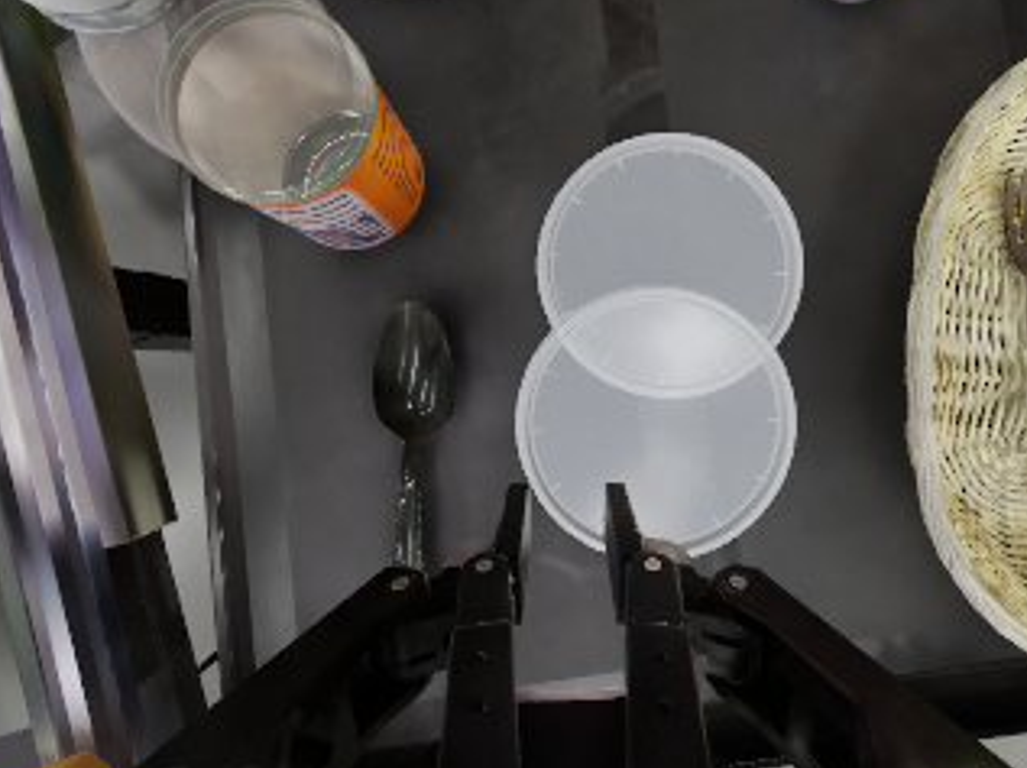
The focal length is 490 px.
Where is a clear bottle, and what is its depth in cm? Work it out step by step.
Pixel: (257, 89)
Edge pixels: (178, 158), (326, 10)
Size in the image = sqrt((326 - 178)**2 + (158 - 10)**2) = 209 px
Physical size ~ 5.3 cm
Distance from the camera = focal length * physical size / size in the image = 490 * 5.3 / 209 = 12.4 cm
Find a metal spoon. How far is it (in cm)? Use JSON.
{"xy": [406, 367], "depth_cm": 21.3}
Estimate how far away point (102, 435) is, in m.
0.24
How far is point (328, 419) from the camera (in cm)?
21.7
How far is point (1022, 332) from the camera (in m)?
0.22
